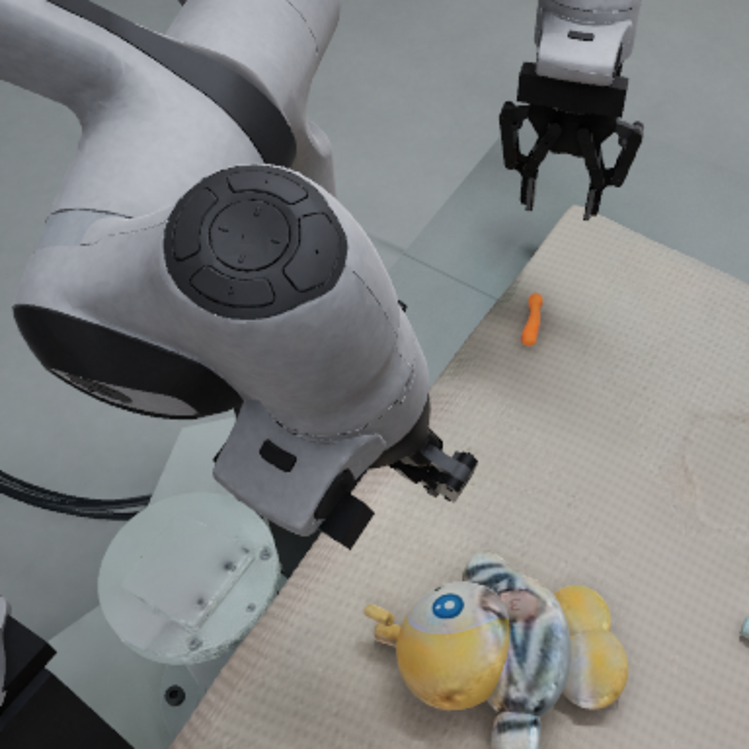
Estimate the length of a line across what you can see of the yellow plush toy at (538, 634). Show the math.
True size: about 18.7 cm
Endpoints: (415, 694), (606, 602)
Size in the image = sqrt((606 - 415)^2 + (694 - 602)^2) = 212 px
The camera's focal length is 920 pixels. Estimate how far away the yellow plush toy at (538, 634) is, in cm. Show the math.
Depth = focal length * true size / size in the image = 920 * 18.7 / 212 = 81.2 cm
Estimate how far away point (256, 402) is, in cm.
49.4
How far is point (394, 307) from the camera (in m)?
0.43
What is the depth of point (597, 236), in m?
1.13
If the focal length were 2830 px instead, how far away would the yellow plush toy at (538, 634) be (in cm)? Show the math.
Depth = focal length * true size / size in the image = 2830 * 18.7 / 212 = 249.6 cm
